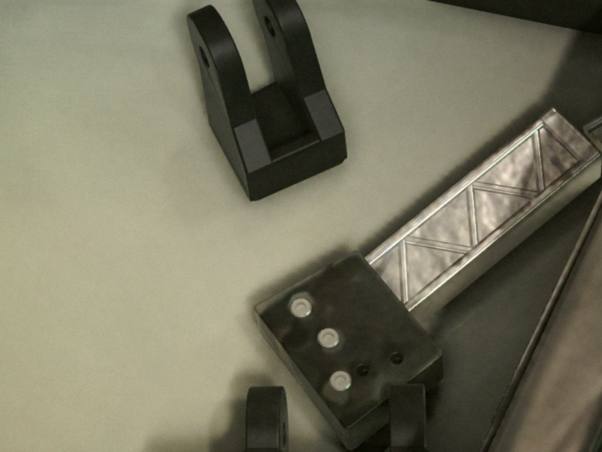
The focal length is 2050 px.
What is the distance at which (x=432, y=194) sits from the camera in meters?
0.529

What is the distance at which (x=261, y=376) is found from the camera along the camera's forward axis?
0.507 metres

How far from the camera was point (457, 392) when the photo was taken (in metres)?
0.501

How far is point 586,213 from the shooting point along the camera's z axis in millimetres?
522

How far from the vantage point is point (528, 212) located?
50.6cm

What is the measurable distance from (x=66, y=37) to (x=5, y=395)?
108mm

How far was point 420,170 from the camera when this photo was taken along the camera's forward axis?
533 mm

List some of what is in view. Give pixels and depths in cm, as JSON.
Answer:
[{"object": "black bracket", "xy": [267, 414], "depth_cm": 47.3}]

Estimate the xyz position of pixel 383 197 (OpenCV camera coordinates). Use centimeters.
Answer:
(2.1, -0.7, 53.0)

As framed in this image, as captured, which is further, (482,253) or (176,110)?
(176,110)

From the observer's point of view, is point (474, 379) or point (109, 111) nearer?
point (474, 379)

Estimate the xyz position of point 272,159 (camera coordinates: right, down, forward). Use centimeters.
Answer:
(-0.7, -1.7, 52.0)

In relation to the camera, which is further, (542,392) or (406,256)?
(406,256)

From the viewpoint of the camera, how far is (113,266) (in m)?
0.526

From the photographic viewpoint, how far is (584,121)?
53.6cm

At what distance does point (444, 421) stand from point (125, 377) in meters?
0.080

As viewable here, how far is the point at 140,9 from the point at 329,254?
0.095 meters

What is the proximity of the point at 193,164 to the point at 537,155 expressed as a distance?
9.1cm
